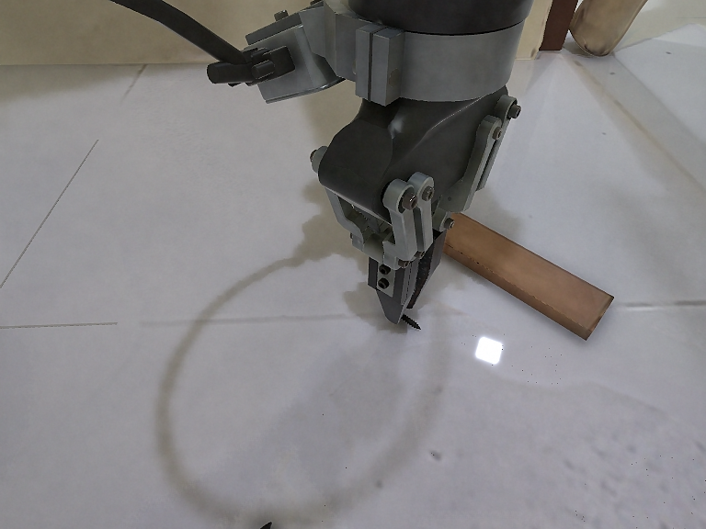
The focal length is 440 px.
<question>depth from camera for the short brown wood strip at 552,298
(in cm)</question>
<answer>25.4</answer>
<question>Could you check which is nearer to the camera, the spot at pixel 513,160 or the spot at pixel 596,288?</question>
<answer>spot at pixel 596,288</answer>
<question>Measure the straight-line distance from the short brown wood strip at 552,298 to the spot at pixel 554,459. (in cm)</question>
<answer>9.1</answer>
<question>does the spot at pixel 568,517 sit further than 10 centimetres away from the lens</question>
<answer>Yep</answer>
<question>Give me the depth of the spot at pixel 616,191. (in cm)</question>
<answer>34.1</answer>
<question>How far does the camera sit from the spot at pixel 290,526? (in cm)</question>
<answer>18.1</answer>
<question>Check whether the spot at pixel 554,459 lies at a greater depth than the spot at pixel 402,227.</question>
<answer>Yep</answer>
